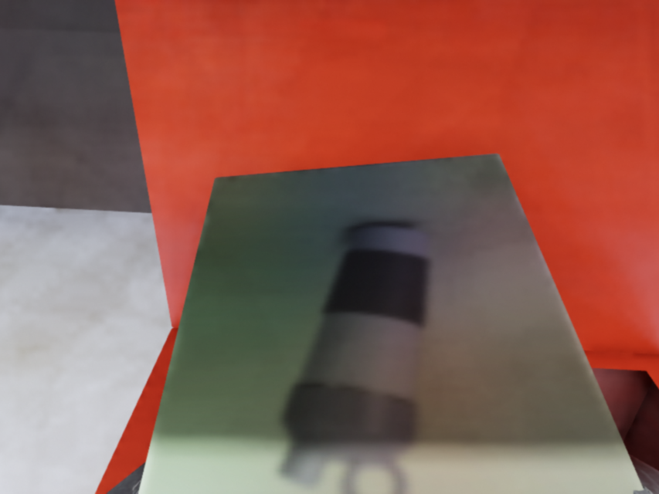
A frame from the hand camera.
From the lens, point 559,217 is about 197 mm away.
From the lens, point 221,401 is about 85 mm away.
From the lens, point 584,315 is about 222 mm away.
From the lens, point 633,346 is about 231 mm away.
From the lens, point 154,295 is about 448 mm away.
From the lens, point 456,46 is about 165 mm away.
